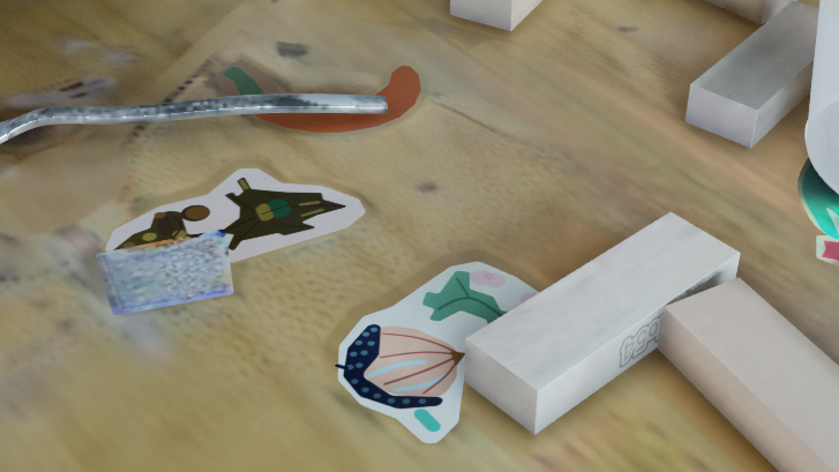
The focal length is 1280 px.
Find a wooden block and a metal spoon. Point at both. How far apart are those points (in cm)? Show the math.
Wooden block: at (557, 338), depth ≈ 30.2 cm
Metal spoon: at (193, 109), depth ≈ 37.9 cm
Offset across the image ≈ 12.6 cm
Depth offset = 37.9 − 30.2 = 7.7 cm
Distance = √(offset across the image² + depth offset²) = √(12.6² + 7.7²) = 14.8 cm
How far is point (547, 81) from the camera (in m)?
0.42
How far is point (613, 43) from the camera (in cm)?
45.0
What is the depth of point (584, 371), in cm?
30.0
